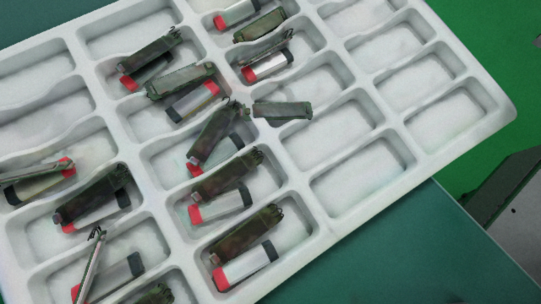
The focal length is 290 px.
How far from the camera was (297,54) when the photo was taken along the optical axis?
1.012 ft

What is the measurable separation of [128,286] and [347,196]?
20.0cm

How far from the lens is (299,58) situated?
12.09 inches

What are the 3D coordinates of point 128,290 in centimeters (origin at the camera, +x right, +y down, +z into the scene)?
(-11.1, 10.9, 22.5)

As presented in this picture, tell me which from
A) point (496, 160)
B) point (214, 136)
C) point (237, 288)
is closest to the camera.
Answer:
point (237, 288)

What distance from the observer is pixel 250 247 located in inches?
9.81

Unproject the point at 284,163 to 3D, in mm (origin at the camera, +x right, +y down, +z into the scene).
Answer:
(12, 10, 252)

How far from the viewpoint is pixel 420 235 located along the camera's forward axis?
0.26 meters

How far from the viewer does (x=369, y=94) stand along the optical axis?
278 millimetres

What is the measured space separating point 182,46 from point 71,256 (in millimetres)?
218

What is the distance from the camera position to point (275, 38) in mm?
305

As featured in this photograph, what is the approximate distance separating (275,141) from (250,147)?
0.074ft

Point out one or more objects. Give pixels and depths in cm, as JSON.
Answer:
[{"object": "module", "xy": [128, 266], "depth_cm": 23.0}]

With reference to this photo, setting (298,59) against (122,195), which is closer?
(122,195)

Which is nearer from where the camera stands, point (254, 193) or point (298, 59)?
point (254, 193)

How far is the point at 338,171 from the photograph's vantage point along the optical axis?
0.27 m

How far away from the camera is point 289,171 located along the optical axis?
250 millimetres

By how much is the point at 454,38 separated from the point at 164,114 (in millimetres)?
311
